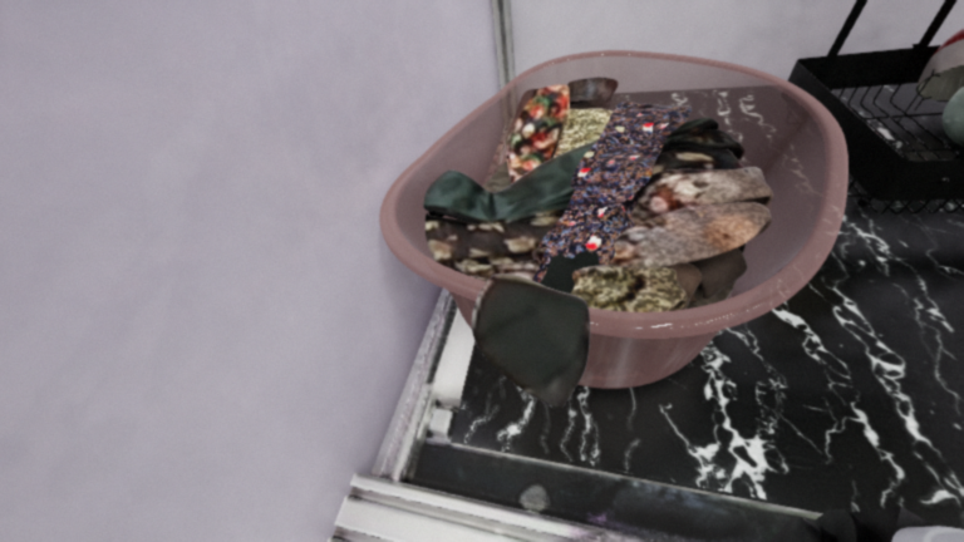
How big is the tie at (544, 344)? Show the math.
Real size ~ 7.3 cm
Endpoints: (472, 318), (587, 360)
Apparent size = sqrt((587 - 472)**2 + (360 - 318)**2) = 122 px
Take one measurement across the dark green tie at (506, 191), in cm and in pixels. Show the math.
Real size ~ 15.9 cm
Endpoints: (424, 207), (570, 179)
Apparent size = sqrt((570 - 424)**2 + (207 - 179)**2) = 149 px
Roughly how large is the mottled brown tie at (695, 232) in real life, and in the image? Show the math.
Real size ~ 12.8 cm
Endpoints: (615, 249), (771, 218)
Apparent size = sqrt((771 - 615)**2 + (249 - 218)**2) = 159 px
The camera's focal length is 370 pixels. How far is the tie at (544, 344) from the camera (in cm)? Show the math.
Distance = focal length * real size / apparent size = 370 * 7.3 / 122 = 22.1 cm
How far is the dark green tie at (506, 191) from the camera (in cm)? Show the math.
Distance = focal length * real size / apparent size = 370 * 15.9 / 149 = 39.5 cm
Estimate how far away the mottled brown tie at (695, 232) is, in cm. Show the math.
Distance = focal length * real size / apparent size = 370 * 12.8 / 159 = 29.8 cm
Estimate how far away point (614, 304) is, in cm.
27.4
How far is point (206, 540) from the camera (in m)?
0.199
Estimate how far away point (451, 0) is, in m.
0.475
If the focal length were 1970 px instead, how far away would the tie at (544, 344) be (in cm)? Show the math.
Distance = focal length * real size / apparent size = 1970 * 7.3 / 122 = 117.9 cm
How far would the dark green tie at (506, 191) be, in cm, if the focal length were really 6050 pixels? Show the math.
Distance = focal length * real size / apparent size = 6050 * 15.9 / 149 = 645.6 cm
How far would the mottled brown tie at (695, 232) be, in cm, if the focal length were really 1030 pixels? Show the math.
Distance = focal length * real size / apparent size = 1030 * 12.8 / 159 = 82.9 cm
